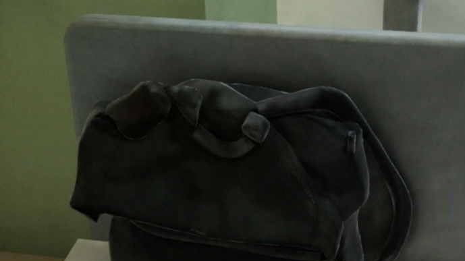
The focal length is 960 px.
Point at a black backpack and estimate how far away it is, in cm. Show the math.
Position in the image: (181, 228)
Opposite edges: (72, 190), (407, 190)
Span in the image = 407 - 72 = 335 px
Physical span: about 48.9 cm
Depth = focal length * physical span / span in the image = 960 * 48.9 / 335 = 140.1 cm
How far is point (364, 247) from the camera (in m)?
1.529
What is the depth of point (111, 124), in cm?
134.3
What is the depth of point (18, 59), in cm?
248.4
